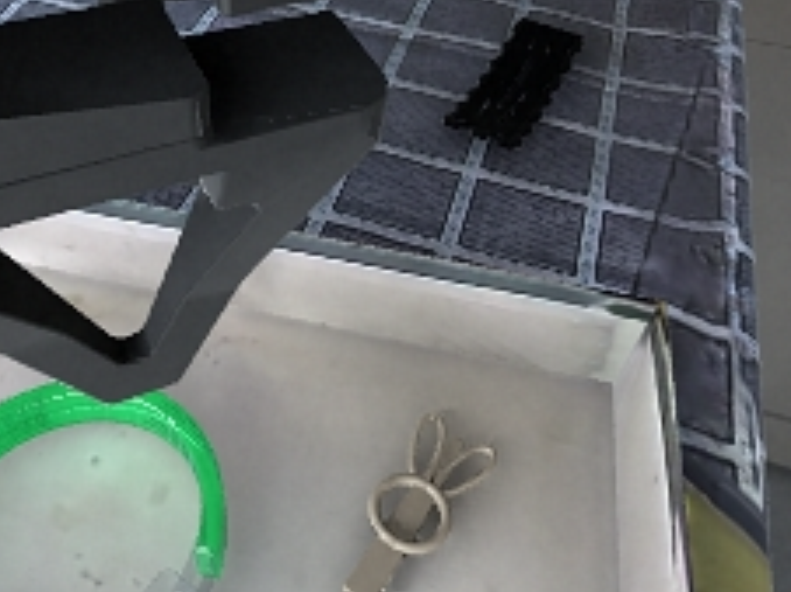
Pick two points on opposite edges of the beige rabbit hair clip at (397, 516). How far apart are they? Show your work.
Physical size: about 1.8 cm
Edge pixels: (371, 499), (440, 544)
Size in pixels = sqrt((440 - 371)^2 + (544 - 499)^2) = 82 px
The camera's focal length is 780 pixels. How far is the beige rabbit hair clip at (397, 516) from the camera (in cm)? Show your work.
Distance = focal length * physical size / size in pixels = 780 * 1.8 / 82 = 17.1 cm
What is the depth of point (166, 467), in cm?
19.4
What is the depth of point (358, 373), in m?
0.214
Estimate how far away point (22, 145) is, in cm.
7.1
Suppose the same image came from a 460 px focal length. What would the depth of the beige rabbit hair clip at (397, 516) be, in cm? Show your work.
Distance = focal length * physical size / size in pixels = 460 * 1.8 / 82 = 10.1 cm
